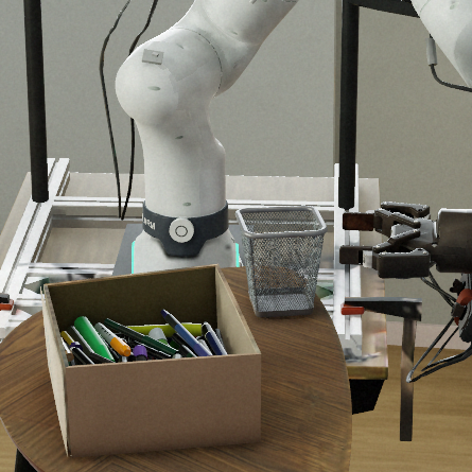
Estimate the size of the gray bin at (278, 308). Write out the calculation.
Physical span ≈ 13.5 cm
Edges: (280, 207), (288, 316)
Apparent span = √((288 − 280)² + (316 − 207)²) = 109 px
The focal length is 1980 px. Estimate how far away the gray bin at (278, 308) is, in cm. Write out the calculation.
Depth = focal length × physical span ÷ apparent span = 1980 × 13.5 ÷ 109 = 245.2 cm
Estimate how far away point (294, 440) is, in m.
2.045
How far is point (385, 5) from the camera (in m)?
2.958
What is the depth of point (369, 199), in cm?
331.2
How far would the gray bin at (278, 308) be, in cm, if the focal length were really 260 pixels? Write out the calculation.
Depth = focal length × physical span ÷ apparent span = 260 × 13.5 ÷ 109 = 32.2 cm
